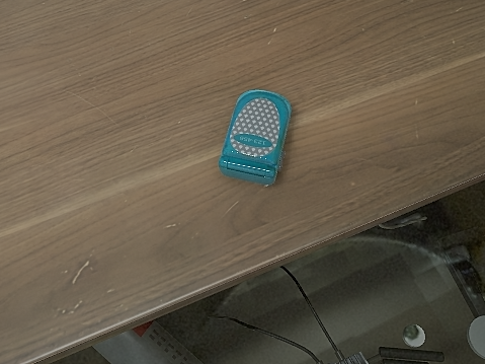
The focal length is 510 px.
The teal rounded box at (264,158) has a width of 5.2 centimetres.
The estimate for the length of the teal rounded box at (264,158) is 8.6 centimetres.
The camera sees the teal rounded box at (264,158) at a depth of 44.3 centimetres.
